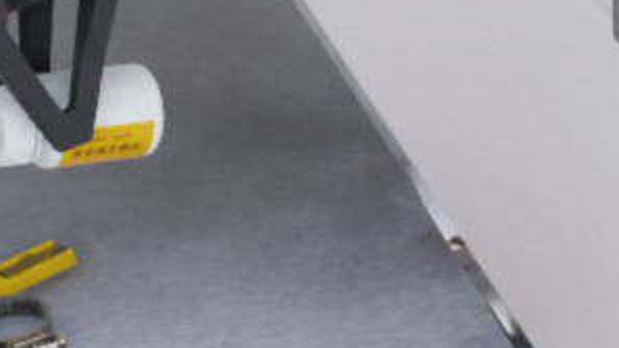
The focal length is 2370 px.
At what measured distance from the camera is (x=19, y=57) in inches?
32.98

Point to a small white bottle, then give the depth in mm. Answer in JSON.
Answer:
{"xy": [121, 121], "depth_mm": 877}

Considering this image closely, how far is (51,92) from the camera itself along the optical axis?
2.846 feet

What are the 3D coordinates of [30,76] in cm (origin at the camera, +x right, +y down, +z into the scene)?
(-10.0, -3.5, 84.5)

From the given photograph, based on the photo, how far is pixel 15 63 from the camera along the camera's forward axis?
838mm

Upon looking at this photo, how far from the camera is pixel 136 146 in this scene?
886mm

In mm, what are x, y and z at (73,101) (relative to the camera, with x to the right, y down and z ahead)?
(-86, -27, 861)

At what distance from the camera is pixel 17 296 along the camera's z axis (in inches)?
35.99

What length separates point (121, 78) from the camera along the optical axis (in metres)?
0.883

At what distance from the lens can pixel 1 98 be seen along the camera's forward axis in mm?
862

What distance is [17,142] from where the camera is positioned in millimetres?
862
